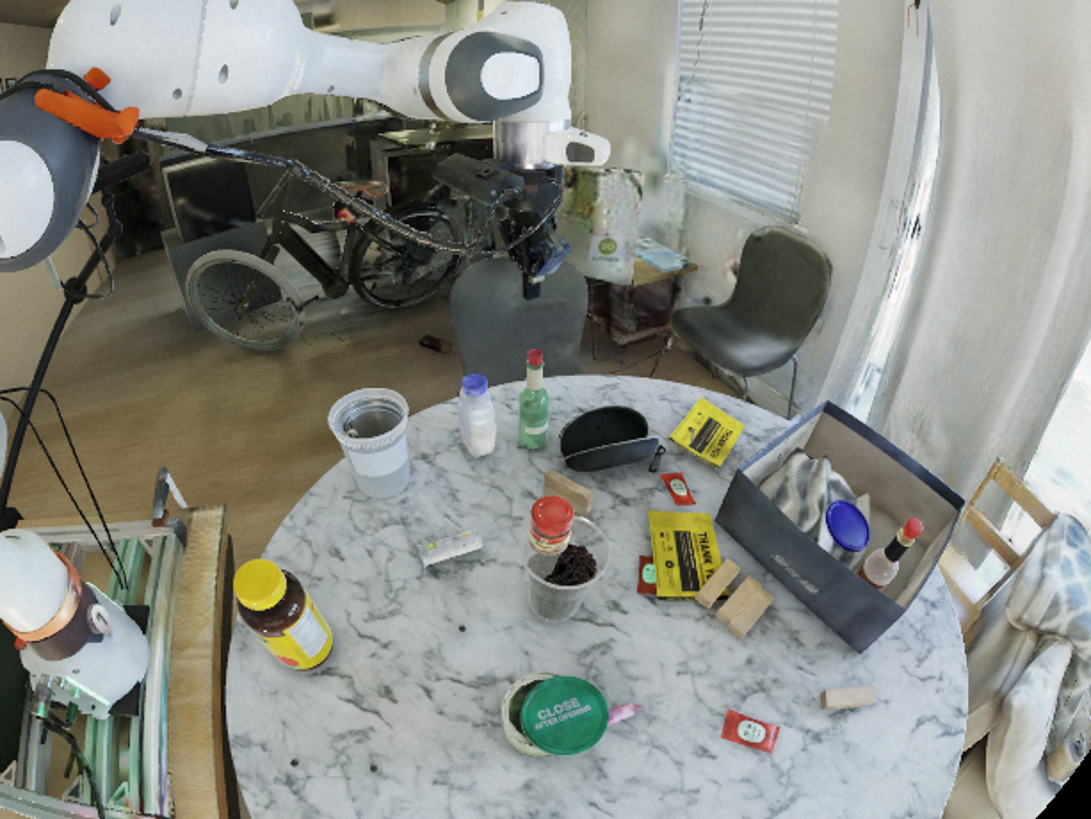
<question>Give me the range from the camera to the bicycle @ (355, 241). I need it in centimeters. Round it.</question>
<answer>235 cm</answer>
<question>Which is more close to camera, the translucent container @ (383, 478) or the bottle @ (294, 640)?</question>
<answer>The bottle</answer>
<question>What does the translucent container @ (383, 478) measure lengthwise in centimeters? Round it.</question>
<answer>17 cm</answer>
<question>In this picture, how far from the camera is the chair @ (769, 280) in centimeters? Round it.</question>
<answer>173 cm</answer>
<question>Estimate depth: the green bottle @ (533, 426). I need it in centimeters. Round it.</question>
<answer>77 cm</answer>
